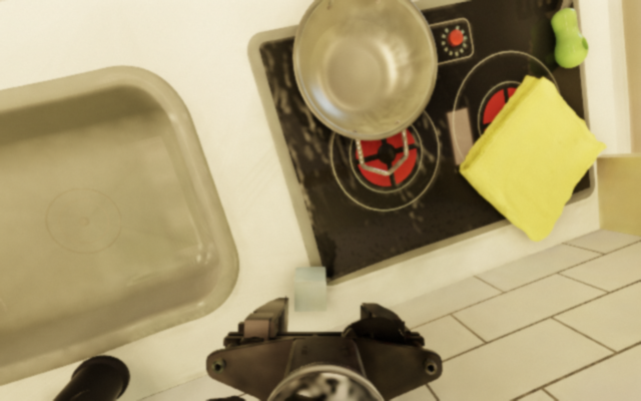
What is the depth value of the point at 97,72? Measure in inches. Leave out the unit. 7.1
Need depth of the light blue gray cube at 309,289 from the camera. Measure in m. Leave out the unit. 0.202
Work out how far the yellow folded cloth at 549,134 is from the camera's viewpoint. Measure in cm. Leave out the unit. 24.2
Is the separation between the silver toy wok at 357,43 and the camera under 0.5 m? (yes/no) Yes
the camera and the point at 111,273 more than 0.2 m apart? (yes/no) Yes
